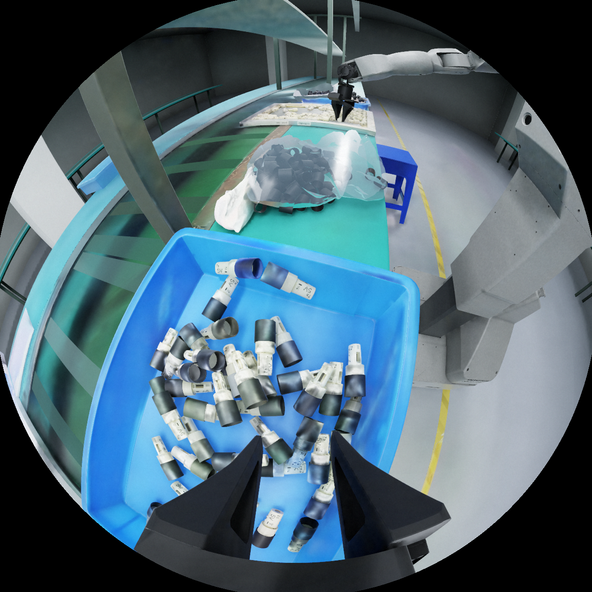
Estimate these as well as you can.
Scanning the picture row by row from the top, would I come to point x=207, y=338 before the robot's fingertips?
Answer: Yes.
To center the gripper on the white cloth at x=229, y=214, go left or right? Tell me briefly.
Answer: Should be left.
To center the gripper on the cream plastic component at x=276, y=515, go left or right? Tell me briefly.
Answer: Should be left.
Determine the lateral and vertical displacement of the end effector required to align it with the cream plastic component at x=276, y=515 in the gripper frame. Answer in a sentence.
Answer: You'd move 2.1 cm to the left and 15.5 cm down.
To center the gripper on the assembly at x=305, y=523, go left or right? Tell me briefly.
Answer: Should be right.
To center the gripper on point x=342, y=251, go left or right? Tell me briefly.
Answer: Should be right.
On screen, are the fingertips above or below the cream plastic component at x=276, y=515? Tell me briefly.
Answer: The fingertips appear above the cream plastic component at x=276, y=515 in the 2D image.
